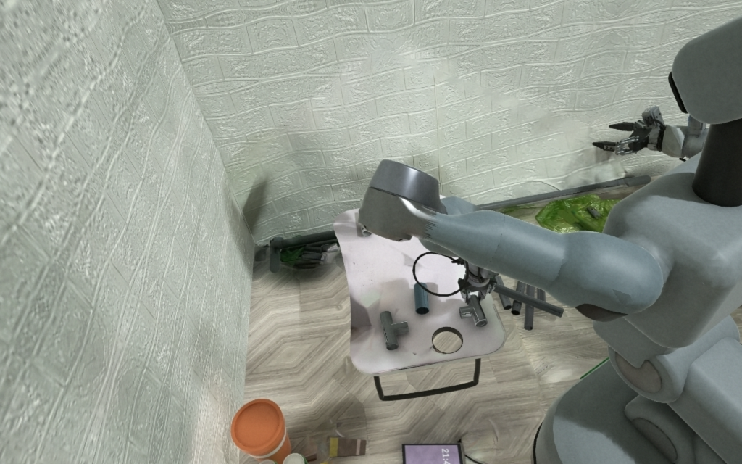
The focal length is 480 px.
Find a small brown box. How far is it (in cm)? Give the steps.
Location: (338, 446)
Edges: (329, 448), (365, 448)
Size in pixels = 365 - 329 = 36 px
Physical size ~ 10.0 cm
Depth = focal length * physical size / size in pixels = 480 * 10.0 / 36 = 133.3 cm
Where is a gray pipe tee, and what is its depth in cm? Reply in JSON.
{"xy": [470, 312], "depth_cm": 122.0}
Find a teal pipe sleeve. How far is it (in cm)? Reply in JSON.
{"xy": [420, 298], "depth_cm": 127.2}
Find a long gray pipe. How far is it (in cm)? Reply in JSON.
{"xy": [515, 294], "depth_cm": 153.6}
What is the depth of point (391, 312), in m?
1.296
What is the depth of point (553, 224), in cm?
179.3
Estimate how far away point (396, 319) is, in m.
1.278
